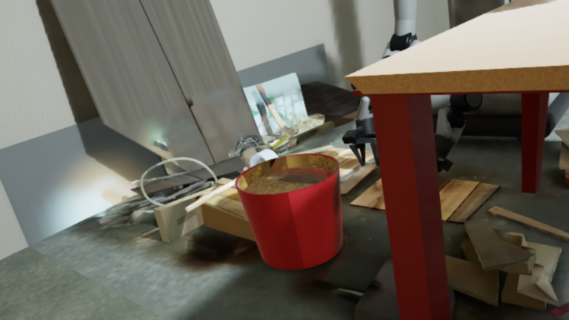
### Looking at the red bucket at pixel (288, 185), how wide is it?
I'd say 203 mm.

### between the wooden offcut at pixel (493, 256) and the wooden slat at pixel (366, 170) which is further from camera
The wooden slat, by depth.

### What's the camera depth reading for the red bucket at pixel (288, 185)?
Depth: 1030 mm.

